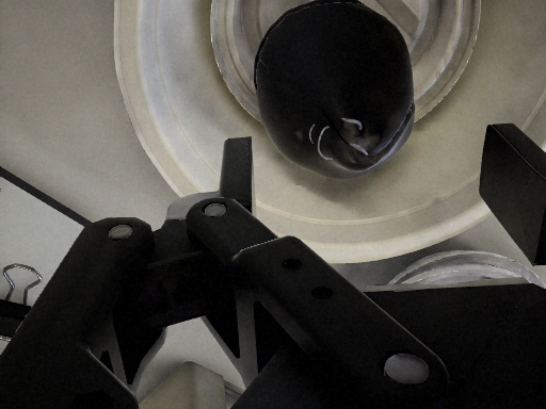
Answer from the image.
Q: what depth is pixel (15, 293) at
Measure in millimeters.
A: Approximately 270 millimeters.
Q: Tell me how far into the scene pixel (224, 168) sits, measured from the camera. Measure in millimeters.
A: Approximately 145 millimeters.
Q: If I'm looking through this camera, how far away is pixel (485, 326), in millimeters?
A: Approximately 93 millimeters.
